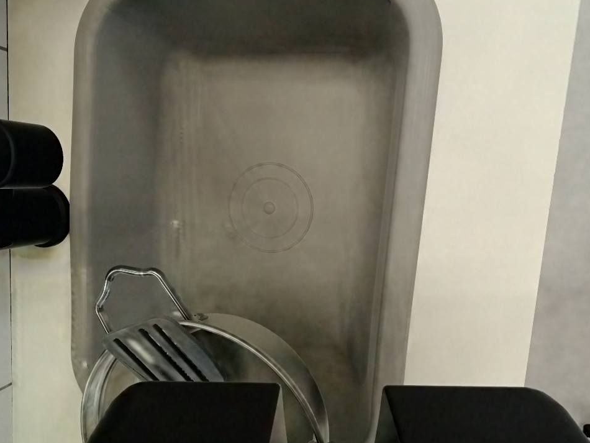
Depth of the spatula located at (141, 344) from the viewer? A rough figure will do.
Answer: 14 cm
Do you think point (453, 248) or point (86, 264) is closer to the camera?
Answer: Point (453, 248)
The spatula located at (141, 344) and point (453, 248): distance? A rough figure will do.
Answer: 13 cm
Is point (348, 207) nearer the camera than point (87, 77) is?
Answer: No
Depth of point (4, 193) from the viewer? A rough figure will do.
Answer: 19 cm
What depth would a depth sensor at the camera report for point (167, 249)? A rough figure will do.
Answer: 27 cm
